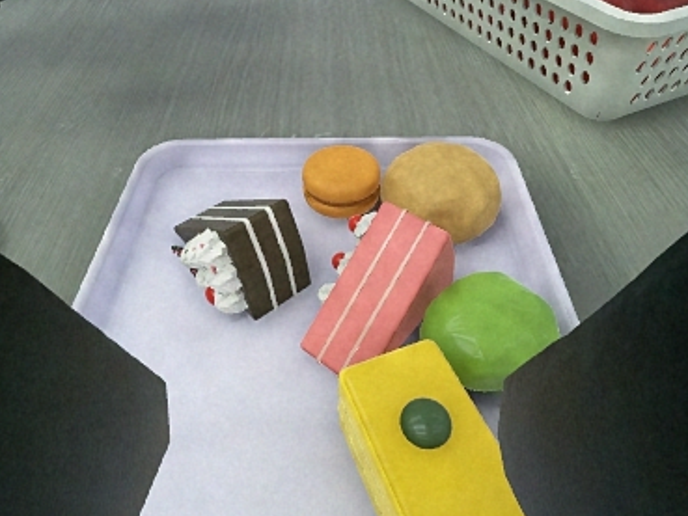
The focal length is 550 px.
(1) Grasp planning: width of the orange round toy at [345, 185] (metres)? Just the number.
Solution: 0.039
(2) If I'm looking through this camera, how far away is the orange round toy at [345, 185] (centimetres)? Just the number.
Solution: 26.7
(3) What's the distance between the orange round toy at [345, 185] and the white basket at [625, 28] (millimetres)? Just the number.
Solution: 169
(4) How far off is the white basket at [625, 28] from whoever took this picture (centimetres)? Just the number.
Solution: 28.6
